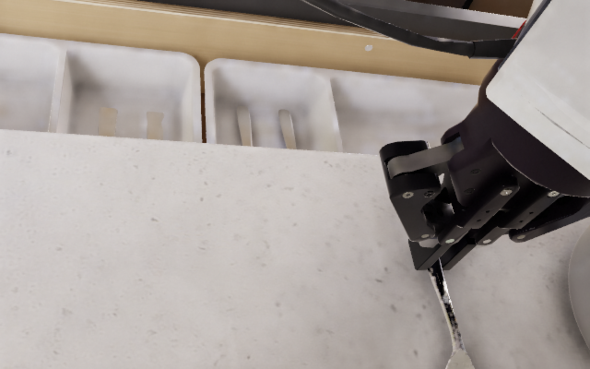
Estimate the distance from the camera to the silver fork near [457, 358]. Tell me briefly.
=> It's roughly 34.0 cm from the lens.
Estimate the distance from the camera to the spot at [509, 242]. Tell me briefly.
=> It's roughly 41.6 cm from the lens.
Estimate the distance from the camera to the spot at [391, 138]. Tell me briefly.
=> It's roughly 67.0 cm from the lens.
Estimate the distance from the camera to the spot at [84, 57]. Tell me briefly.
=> It's roughly 57.9 cm from the lens.
